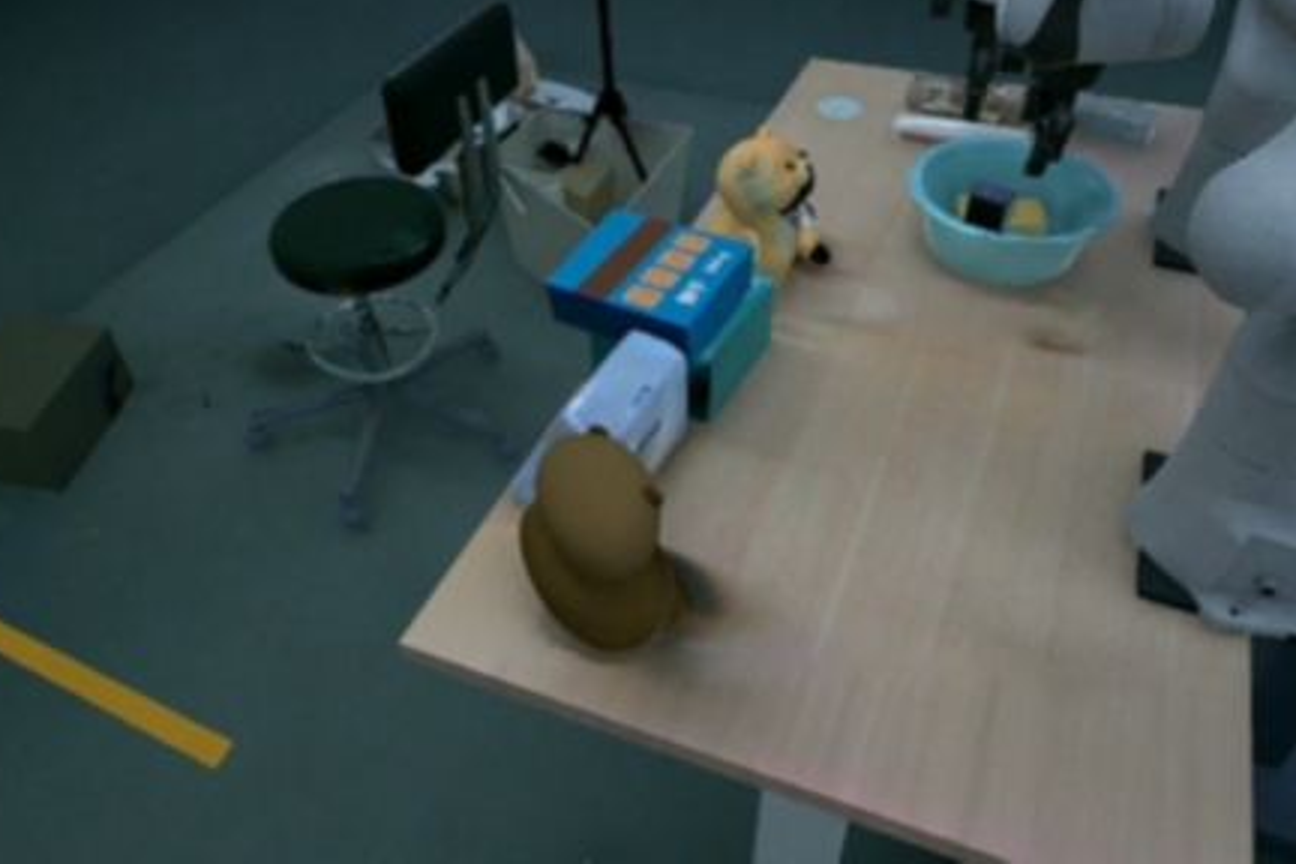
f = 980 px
- the teal box located at (703, 385) → the brown plush toy located at (616, 556) length: 10.8 inches
- the brown plush toy located at (616, 556) len: 7.0 inches
- estimated 3D distance, the swivel chair located at (361, 226) to the blue basin located at (958, 166): 37.8 inches
- the blue cookie box located at (694, 295) width (real): 6.8 inches
